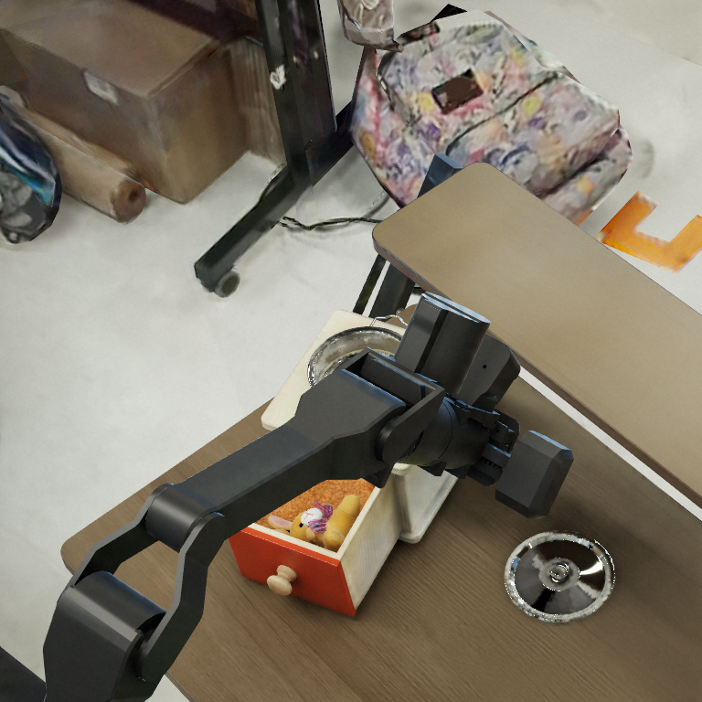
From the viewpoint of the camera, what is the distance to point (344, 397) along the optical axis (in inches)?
57.44

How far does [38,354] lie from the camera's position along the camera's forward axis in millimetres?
3027

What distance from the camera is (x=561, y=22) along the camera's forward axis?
3.403m

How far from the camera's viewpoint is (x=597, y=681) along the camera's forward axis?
1.698m

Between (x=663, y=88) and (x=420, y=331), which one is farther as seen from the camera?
(x=663, y=88)

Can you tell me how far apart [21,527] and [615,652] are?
1.289 meters

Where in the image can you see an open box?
(330, 569)

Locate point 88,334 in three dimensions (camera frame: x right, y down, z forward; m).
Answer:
(-0.400, -0.026, 3.043)

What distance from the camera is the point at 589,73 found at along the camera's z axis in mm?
3306

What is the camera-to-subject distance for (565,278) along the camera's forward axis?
72.30 inches

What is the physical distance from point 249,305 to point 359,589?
1320 mm

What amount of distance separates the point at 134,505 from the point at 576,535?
416 millimetres

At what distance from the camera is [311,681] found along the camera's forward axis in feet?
5.680

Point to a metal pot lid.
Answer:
[565,565]

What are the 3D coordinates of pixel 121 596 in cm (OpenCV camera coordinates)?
(-15.3, 16.3, 133.2)

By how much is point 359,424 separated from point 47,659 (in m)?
0.277

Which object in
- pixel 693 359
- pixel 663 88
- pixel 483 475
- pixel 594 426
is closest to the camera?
pixel 483 475

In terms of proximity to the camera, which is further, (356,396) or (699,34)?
(699,34)

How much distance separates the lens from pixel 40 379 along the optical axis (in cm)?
299.1
